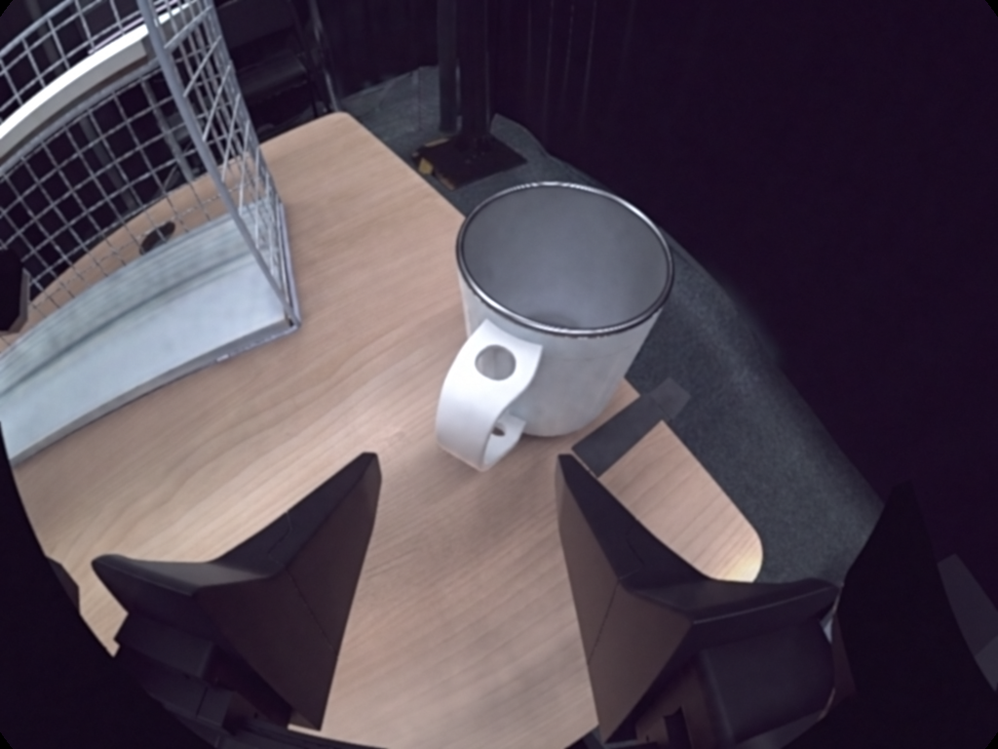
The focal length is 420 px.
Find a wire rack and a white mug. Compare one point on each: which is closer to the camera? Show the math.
Wire rack: at (187, 284), depth ≈ 26.0 cm
White mug: at (587, 295), depth ≈ 22.4 cm
Depths: 22.4 < 26.0
Answer: white mug
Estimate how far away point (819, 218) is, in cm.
63.7
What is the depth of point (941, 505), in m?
0.525
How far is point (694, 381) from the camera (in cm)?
100.2
